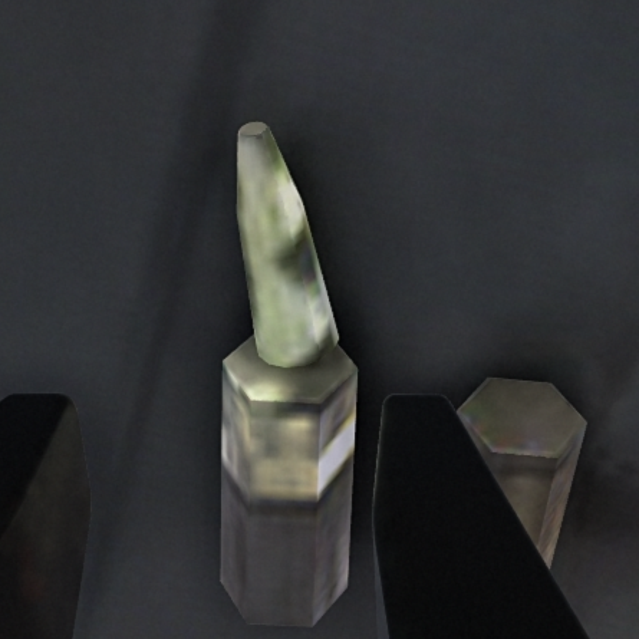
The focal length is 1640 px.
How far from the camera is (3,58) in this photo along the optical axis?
0.112 meters

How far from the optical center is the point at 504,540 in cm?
8.9

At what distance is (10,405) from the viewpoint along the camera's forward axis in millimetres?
105

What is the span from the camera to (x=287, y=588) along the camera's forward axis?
12.7cm

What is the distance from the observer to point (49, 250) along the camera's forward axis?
0.397 feet

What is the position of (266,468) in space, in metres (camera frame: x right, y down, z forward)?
(-0.004, 0.011, 0.120)

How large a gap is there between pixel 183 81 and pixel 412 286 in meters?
0.023

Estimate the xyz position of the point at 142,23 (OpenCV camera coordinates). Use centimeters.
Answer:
(-1.2, -2.0, 11.0)

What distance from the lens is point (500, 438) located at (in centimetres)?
11.9

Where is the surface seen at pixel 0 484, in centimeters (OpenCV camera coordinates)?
(-1.8, 0.9, 9.6)

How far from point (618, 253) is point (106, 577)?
0.053 m

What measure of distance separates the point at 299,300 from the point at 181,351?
1.4 cm

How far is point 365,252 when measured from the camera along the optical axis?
11.9 centimetres

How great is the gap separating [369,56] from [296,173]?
11mm

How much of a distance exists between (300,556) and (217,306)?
0.78 inches

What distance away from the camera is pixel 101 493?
135mm

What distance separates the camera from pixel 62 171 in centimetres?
11.7

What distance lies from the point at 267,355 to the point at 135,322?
0.012m
